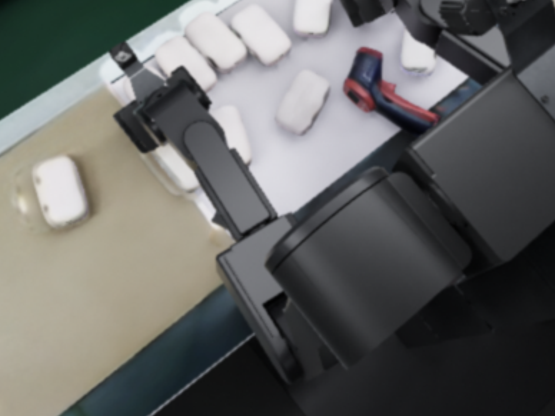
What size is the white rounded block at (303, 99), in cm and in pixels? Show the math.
Physical size ≈ 9.3 cm
Opposite edges: (288, 128), (318, 74)
Size in the image = √((318 − 288)² + (128 − 74)²) = 62 px
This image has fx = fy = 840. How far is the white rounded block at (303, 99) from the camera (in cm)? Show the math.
Distance from the camera = focal length × physical size / size in the image = 840 × 9.3 / 62 = 126.0 cm
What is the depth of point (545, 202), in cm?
62.9
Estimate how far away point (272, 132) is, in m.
1.261
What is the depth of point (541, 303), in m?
0.817
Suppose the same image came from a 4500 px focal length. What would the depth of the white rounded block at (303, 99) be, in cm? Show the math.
Distance from the camera = focal length × physical size / size in the image = 4500 × 9.3 / 62 = 675.0 cm
